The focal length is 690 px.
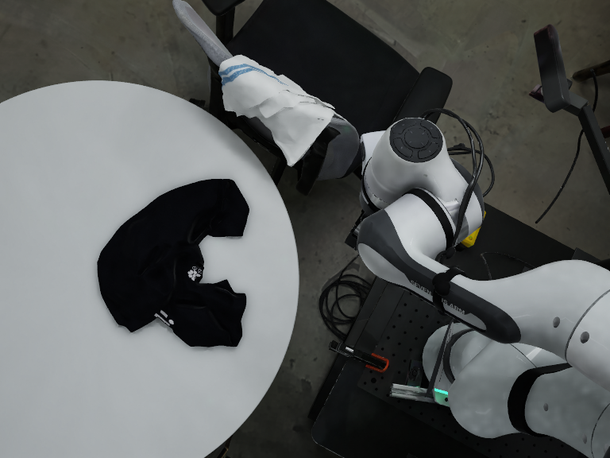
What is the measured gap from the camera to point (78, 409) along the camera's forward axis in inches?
57.32

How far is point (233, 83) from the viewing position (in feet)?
4.277

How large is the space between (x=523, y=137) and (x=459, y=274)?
1684 mm

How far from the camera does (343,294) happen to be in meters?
2.249

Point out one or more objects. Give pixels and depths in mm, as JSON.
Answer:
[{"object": "black shirt", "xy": [133, 285], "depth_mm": 1435}, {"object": "white towel", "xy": [255, 96], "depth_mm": 1300}]

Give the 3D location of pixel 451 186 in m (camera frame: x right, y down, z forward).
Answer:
(0.189, -0.055, 0.896)

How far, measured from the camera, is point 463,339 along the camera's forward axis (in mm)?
1215

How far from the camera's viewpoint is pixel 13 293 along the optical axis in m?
1.485

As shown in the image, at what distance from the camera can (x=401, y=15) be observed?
241.5 centimetres

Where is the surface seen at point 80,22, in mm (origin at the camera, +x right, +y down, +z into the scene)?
(-756, -695, 2340)

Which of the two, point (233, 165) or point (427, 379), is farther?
point (233, 165)

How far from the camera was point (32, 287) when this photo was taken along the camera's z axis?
148.9 centimetres

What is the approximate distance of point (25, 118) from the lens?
154.8 cm

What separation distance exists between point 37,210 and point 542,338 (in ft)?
3.745

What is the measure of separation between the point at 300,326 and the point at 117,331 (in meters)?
0.839

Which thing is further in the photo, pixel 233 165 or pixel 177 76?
pixel 177 76

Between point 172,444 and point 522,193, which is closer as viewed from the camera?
point 172,444

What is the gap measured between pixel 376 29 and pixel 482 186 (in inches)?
25.61
